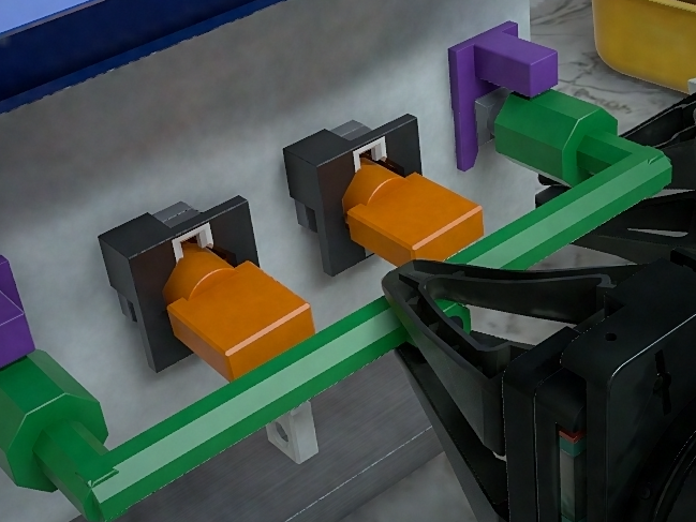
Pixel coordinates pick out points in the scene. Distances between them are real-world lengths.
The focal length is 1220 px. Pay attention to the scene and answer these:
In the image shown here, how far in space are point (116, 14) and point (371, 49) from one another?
0.086m

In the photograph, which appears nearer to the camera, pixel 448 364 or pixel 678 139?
pixel 448 364

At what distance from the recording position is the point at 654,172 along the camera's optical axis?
38.2 cm

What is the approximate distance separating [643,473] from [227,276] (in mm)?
147

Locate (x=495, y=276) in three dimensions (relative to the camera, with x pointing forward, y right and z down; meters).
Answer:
(0.326, 0.039, 0.004)

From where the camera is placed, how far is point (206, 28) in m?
0.355

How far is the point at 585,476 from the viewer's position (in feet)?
0.845

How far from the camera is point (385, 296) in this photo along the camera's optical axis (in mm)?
332

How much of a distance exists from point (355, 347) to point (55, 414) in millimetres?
80

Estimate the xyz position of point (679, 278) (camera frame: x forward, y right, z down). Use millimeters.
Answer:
(257, 70, 4)

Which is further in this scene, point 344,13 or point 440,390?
point 344,13

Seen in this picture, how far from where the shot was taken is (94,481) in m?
0.287

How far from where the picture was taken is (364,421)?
1.665 ft

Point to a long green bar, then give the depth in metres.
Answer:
(45, 435), 0.304 metres

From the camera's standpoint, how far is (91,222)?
353 mm

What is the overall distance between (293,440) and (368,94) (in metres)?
0.127

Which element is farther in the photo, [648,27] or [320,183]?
[648,27]

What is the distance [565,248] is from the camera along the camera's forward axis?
24.84 inches
